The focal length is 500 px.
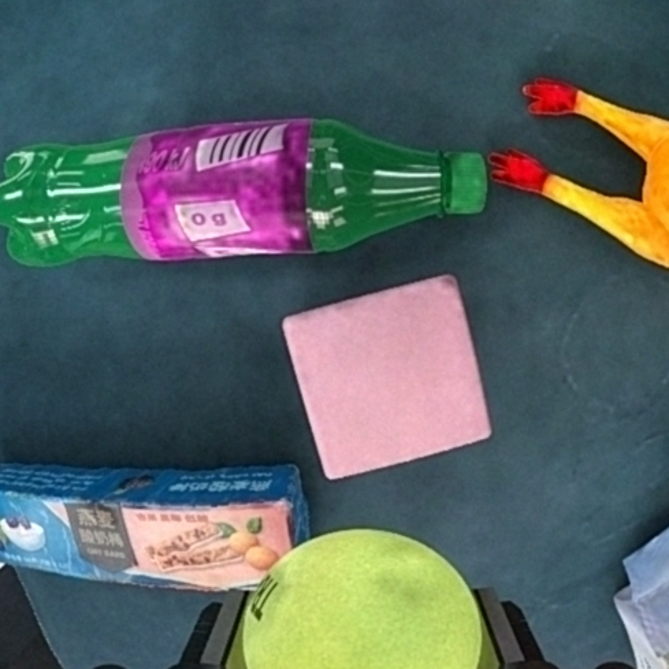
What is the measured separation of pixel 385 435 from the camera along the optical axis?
0.19 metres

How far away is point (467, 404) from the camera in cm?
19.0

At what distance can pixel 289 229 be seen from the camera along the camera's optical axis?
201 millimetres

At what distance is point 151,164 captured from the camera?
19.2cm

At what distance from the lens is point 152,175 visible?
0.19 m

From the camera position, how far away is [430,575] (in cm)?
11.6

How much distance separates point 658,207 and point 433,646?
215mm

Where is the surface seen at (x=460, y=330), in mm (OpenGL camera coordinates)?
(48, 1, -186)

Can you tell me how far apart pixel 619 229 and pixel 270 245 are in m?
0.17

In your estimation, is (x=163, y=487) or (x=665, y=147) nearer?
(x=665, y=147)

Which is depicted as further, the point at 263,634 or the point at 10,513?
the point at 10,513

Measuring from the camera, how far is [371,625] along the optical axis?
0.10 m

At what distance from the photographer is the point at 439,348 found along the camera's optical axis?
188 mm

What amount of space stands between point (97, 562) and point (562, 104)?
1.158ft

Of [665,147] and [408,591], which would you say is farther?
[665,147]

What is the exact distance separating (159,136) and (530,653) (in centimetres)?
23.5

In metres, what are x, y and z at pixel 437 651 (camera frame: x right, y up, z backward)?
(0.023, -0.076, -0.100)
